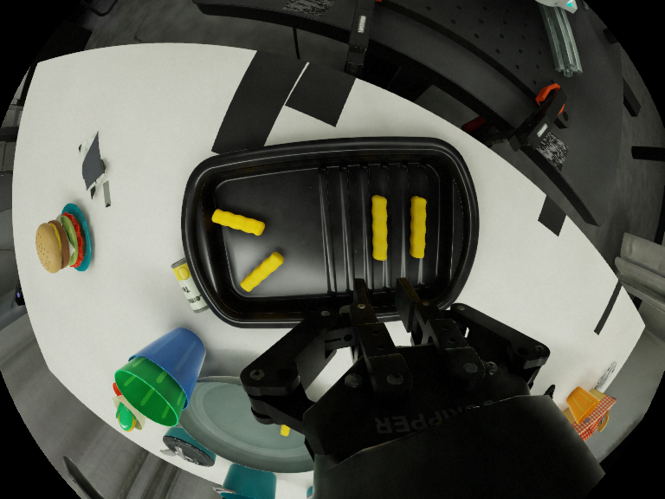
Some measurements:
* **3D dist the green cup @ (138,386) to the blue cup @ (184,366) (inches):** 3.0
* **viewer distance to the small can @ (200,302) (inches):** 8.0
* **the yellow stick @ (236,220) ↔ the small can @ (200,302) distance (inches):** 3.4
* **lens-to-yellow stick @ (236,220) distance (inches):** 7.6
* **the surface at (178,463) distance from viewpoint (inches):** 15.2
